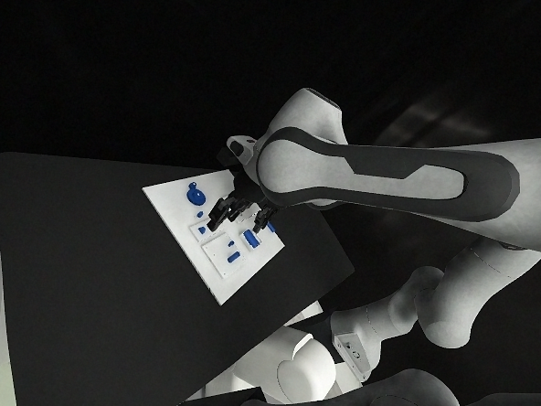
Query: depth from camera for the surface at (51, 301)
Answer in a sentence.
Result: By my estimate, the surface at (51, 301) is 40 cm from the camera.
Query: What is the distance between the camera and the surface at (237, 177)? Answer in a sentence.
Result: The surface at (237, 177) sits 46 cm from the camera.
Query: What's the range from the camera to the surface at (117, 183)? Answer in a sentence.
Result: The surface at (117, 183) appears at a camera distance of 61 cm.
Query: What's the length of the vector from the surface at (51, 203) to the surface at (237, 177)? Answer in a sentence.
Result: The straight-line distance between the surface at (51, 203) and the surface at (237, 177) is 40 cm.
